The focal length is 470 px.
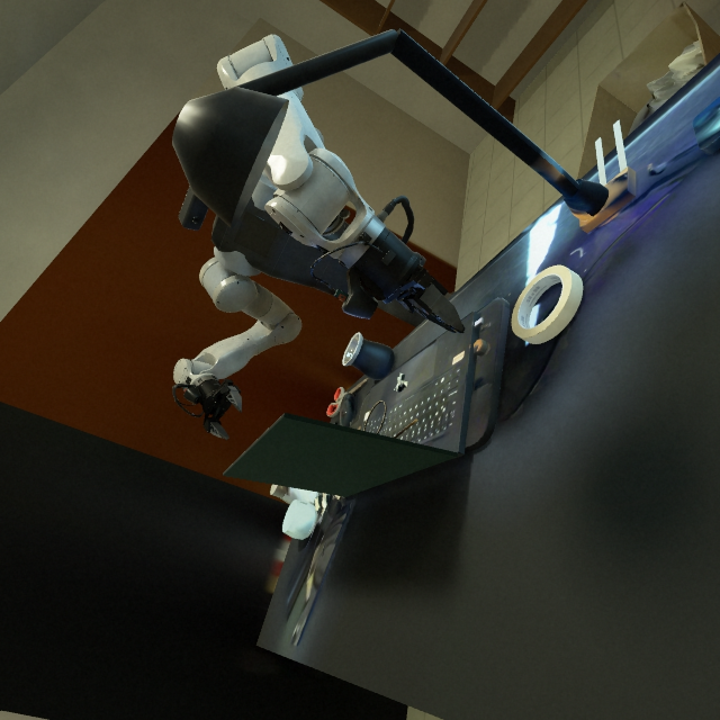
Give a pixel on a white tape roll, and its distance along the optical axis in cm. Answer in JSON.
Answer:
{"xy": [561, 317], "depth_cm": 56.0}

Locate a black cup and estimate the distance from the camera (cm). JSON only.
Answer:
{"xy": [372, 353], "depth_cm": 102.9}

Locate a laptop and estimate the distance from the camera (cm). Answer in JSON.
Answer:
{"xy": [443, 388], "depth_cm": 72.6}

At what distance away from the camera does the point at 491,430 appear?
0.606 meters

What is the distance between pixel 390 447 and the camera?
1.971ft

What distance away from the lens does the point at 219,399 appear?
124.7cm

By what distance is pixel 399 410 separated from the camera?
0.845 m

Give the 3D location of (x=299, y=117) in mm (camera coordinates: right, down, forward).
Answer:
(-75, -303, 583)

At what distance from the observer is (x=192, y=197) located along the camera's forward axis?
102.6cm

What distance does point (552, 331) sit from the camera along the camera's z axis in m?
0.571

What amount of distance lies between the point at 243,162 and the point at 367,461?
44.3cm

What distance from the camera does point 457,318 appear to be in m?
0.616

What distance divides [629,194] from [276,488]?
909mm

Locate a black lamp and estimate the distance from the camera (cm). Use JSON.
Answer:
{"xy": [224, 179], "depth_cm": 36.8}

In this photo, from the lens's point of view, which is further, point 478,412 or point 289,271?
point 289,271

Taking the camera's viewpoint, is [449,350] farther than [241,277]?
No

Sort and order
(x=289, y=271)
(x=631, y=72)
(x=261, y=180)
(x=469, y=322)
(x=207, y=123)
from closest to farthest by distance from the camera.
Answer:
(x=207, y=123) < (x=469, y=322) < (x=261, y=180) < (x=289, y=271) < (x=631, y=72)

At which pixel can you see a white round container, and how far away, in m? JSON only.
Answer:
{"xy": [303, 521], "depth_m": 1.055}

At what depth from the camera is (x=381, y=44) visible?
0.445 meters

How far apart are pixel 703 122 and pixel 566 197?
0.147 metres

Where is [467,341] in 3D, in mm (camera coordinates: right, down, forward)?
(166, -29, 720)

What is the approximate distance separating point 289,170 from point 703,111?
1.471 feet
